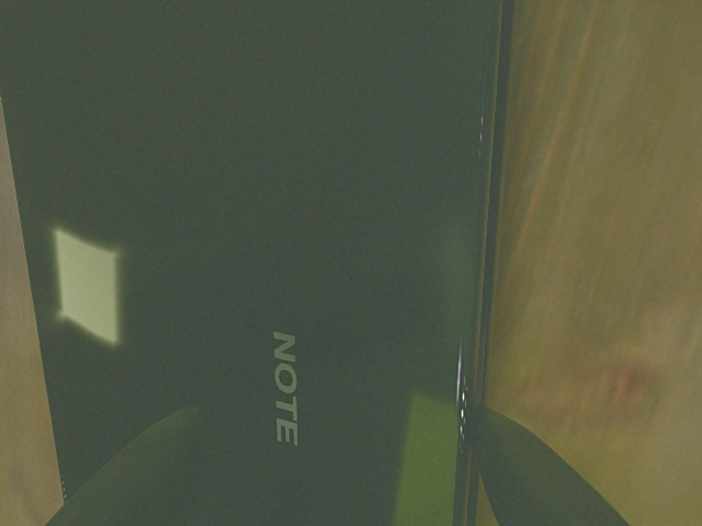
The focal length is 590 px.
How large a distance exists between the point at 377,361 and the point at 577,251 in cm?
7.1

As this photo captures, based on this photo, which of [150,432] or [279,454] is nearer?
[150,432]

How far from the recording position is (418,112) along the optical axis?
0.531 ft

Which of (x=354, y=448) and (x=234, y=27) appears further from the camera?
(x=354, y=448)

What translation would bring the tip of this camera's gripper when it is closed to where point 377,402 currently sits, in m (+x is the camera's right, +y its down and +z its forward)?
(0.010, -0.006, 0.003)

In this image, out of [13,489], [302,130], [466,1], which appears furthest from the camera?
[13,489]

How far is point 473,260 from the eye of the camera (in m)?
0.17

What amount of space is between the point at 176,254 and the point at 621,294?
0.495 ft

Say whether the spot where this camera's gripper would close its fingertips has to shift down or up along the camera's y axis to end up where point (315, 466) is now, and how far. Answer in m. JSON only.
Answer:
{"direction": "down", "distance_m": 0.021}

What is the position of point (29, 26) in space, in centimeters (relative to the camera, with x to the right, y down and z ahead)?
(-12.0, -8.8, 21.9)

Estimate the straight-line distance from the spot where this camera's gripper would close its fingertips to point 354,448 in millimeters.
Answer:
17

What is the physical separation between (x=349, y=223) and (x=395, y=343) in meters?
0.04

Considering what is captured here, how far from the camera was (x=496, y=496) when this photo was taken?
0.525 ft

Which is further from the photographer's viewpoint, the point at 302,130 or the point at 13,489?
the point at 13,489

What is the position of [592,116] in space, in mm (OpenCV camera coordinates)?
(70, -42, 170)

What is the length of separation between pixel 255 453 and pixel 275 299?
0.212 ft

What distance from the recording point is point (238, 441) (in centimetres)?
22.4

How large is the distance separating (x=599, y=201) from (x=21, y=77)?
0.706 feet

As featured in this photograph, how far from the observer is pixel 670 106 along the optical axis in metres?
0.16

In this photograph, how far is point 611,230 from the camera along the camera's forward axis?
0.575 ft

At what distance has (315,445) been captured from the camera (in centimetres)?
20.8

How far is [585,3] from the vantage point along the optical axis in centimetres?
16.4

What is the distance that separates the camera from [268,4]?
173 millimetres

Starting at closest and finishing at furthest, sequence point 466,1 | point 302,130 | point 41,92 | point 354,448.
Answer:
point 466,1, point 302,130, point 354,448, point 41,92

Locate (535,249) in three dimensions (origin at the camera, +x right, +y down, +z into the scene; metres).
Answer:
(0.059, -0.004, 0.187)

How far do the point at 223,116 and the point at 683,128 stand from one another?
0.446 ft

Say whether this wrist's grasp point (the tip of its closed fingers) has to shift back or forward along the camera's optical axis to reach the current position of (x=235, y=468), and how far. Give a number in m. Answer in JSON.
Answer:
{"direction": "forward", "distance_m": 0.040}
